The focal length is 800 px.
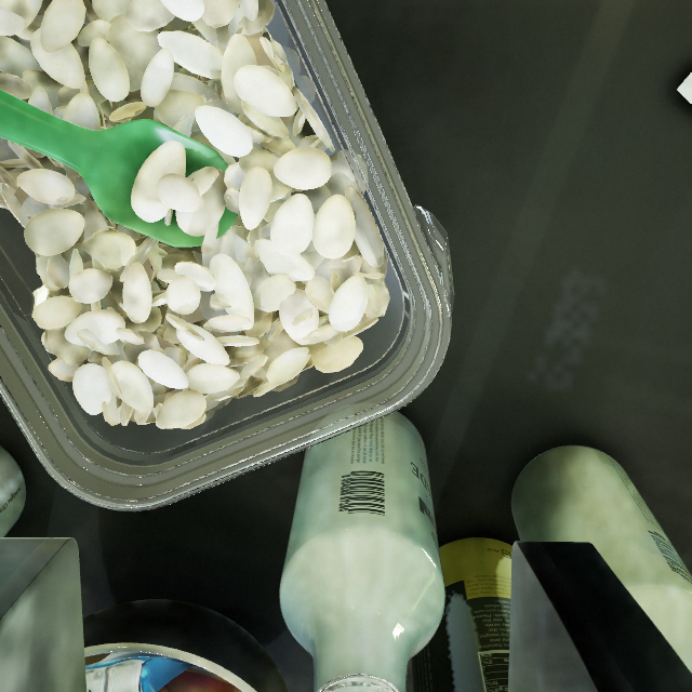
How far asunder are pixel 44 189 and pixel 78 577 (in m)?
0.191

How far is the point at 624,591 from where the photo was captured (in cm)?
6.7

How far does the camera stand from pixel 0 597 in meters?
0.065

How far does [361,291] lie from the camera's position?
24.6 centimetres

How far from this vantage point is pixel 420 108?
0.916 ft

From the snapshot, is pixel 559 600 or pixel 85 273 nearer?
pixel 559 600

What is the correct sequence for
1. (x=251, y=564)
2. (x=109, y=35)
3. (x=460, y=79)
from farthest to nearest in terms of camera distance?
(x=251, y=564), (x=460, y=79), (x=109, y=35)

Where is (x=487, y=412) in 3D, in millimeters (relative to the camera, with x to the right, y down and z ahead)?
(55, 26, 314)

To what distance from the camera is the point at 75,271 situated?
0.254m

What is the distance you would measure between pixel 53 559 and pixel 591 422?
272 mm

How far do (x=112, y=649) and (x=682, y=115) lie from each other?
0.270m

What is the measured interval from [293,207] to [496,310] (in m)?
0.100

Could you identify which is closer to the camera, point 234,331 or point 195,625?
point 234,331

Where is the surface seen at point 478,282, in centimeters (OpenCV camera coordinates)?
(4.9, -2.4, 29.8)

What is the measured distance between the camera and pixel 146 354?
0.254 metres

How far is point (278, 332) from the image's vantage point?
0.842 feet

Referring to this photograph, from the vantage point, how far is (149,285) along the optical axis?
0.250 meters
